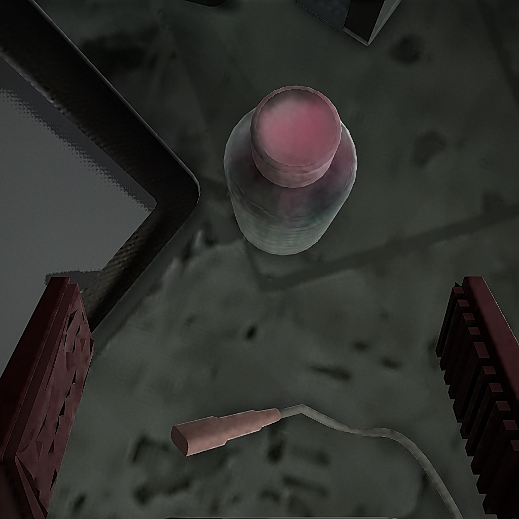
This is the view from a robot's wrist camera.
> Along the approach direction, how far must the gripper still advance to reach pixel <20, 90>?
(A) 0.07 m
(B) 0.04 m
A
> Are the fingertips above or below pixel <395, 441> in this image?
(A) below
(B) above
B
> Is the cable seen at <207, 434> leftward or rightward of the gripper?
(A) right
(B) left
B
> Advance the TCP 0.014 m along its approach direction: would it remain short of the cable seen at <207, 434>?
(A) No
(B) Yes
B
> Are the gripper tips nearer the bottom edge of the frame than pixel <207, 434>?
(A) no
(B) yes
A
